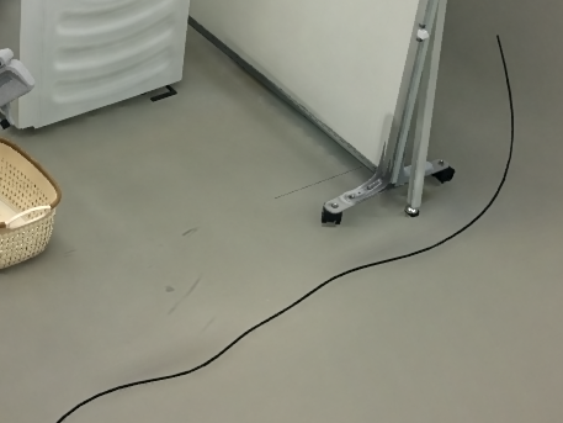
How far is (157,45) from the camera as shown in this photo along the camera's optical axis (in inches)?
163.28

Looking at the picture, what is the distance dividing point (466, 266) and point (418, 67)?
474 mm

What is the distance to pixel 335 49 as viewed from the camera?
3.987 m

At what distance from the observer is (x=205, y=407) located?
3429 mm

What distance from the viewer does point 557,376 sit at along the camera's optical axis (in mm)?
3649

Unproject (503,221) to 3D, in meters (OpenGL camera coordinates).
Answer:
(0.523, -0.023, -4.048)

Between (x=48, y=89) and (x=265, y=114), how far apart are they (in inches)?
22.56

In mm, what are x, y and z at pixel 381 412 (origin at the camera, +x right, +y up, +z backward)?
(204, -410, -3489)

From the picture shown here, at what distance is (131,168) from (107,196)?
0.412 ft

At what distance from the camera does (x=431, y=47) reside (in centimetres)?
378.1

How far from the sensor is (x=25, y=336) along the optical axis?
3518mm

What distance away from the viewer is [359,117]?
13.111ft

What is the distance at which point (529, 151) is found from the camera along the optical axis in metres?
4.289

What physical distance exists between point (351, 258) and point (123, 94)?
73.7 centimetres

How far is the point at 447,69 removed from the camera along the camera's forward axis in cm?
453.1

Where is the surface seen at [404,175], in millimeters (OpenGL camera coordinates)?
(289, 84, -4017)
